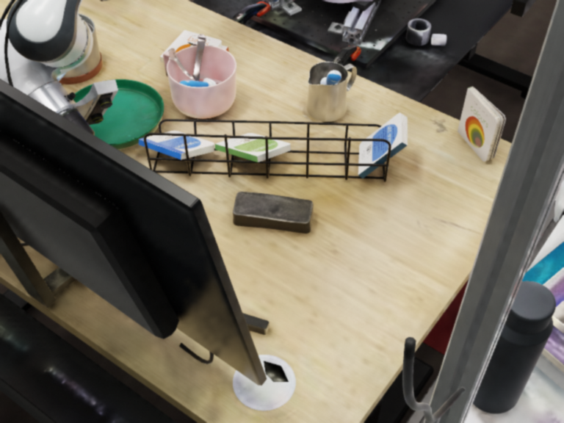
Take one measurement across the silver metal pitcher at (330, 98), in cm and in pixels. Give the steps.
True size ~ 10.9 cm
Edge pixels: (328, 121), (334, 62)
Size in the image = sqrt((334 - 328)**2 + (121 - 62)**2) = 59 px
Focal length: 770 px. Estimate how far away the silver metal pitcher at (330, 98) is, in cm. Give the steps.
Distance from the camera = focal length * true size / size in the image = 770 * 10.9 / 59 = 142.3 cm
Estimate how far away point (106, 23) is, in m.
1.640
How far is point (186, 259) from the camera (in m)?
0.757
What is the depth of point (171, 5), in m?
1.689
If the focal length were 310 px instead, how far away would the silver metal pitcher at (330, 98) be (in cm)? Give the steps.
Distance from the camera = focal length * true size / size in the image = 310 * 10.9 / 59 = 57.3 cm
